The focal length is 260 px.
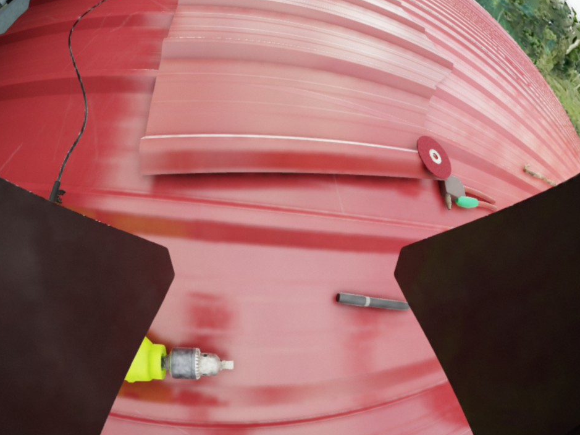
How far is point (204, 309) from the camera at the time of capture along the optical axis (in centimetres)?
31.9

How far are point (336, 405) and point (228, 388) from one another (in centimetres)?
14.8

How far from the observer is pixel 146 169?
327 millimetres

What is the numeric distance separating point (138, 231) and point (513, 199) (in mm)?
1051

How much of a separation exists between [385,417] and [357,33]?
0.95 m

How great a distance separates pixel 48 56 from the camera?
0.36 meters

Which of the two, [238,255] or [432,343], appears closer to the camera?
[432,343]

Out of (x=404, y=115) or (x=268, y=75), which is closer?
(x=268, y=75)

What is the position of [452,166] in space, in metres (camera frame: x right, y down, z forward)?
(0.428, -0.134, 0.597)

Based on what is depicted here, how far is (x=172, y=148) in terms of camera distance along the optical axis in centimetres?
32.8

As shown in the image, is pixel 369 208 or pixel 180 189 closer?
pixel 180 189

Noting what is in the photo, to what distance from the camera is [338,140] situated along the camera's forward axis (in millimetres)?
454

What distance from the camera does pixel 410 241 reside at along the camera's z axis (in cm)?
43.4

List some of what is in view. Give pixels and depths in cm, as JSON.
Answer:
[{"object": "marker", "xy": [382, 304], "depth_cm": 38.2}, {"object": "black power cord", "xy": [54, 194], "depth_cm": 26.0}, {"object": "loose red roofing sheet", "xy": [306, 35], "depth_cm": 57.0}, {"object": "cutting disc", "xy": [433, 165], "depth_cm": 48.1}]

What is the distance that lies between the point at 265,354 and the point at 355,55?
0.70 metres

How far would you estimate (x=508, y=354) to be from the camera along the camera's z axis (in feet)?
0.10

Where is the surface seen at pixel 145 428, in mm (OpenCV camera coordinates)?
(-186, 277, 230)

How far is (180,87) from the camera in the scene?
398 millimetres
